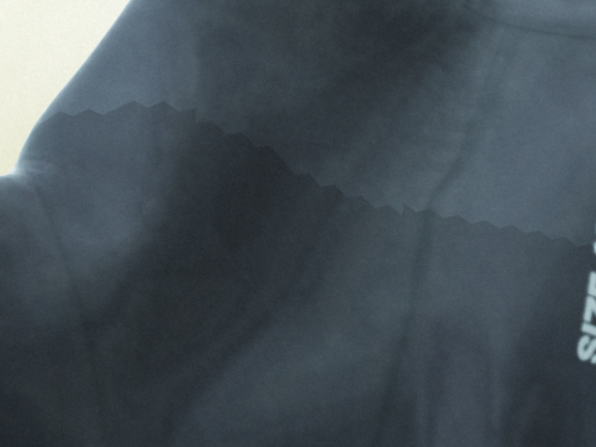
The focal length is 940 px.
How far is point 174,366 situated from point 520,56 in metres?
0.119

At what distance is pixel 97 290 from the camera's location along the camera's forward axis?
17.6 centimetres

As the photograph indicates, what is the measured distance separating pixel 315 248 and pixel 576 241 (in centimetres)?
5.8

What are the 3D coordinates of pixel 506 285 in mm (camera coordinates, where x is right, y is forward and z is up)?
(44, 198, -13)

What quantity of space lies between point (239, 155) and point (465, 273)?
5.4cm

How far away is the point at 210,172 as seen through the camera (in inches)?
7.57

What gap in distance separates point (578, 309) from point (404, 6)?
0.275 feet

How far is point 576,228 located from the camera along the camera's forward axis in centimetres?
20.8

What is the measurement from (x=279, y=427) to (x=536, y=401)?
5.2 centimetres

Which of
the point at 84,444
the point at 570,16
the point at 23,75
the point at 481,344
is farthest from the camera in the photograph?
the point at 23,75

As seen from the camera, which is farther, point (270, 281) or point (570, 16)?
point (570, 16)

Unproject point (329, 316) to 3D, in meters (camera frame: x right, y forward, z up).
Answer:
(0.007, 0.193, -0.019)

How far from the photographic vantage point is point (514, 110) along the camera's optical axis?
0.224 m

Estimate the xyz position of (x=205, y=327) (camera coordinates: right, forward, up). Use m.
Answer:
(-0.018, 0.184, -0.020)

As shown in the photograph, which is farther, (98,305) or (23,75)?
(23,75)

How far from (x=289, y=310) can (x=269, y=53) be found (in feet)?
0.192

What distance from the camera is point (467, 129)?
0.727 ft

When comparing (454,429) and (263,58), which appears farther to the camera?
(263,58)

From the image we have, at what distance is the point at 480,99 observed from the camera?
22.7 cm

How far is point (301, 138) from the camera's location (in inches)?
8.09

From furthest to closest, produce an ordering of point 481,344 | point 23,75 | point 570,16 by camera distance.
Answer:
point 23,75, point 570,16, point 481,344

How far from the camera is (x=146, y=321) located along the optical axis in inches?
7.01

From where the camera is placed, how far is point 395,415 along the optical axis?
18.5 cm
